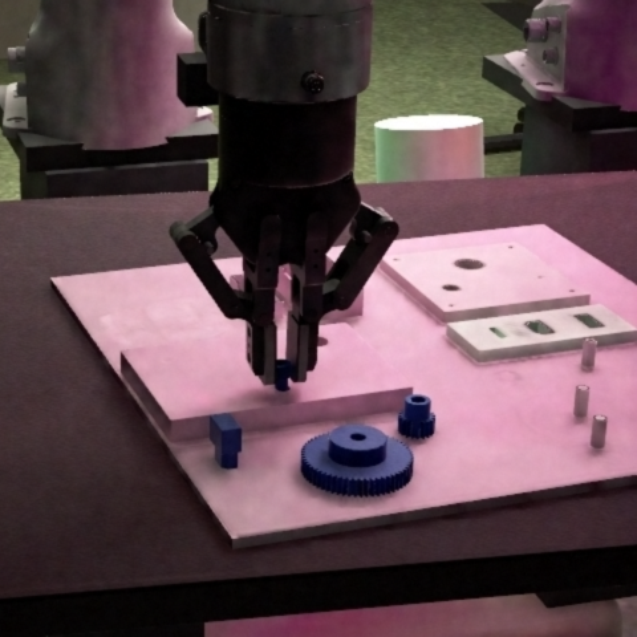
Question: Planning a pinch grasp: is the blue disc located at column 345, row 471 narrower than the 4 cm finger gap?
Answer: Nope.

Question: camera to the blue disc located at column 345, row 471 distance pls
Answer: 93.8 cm.

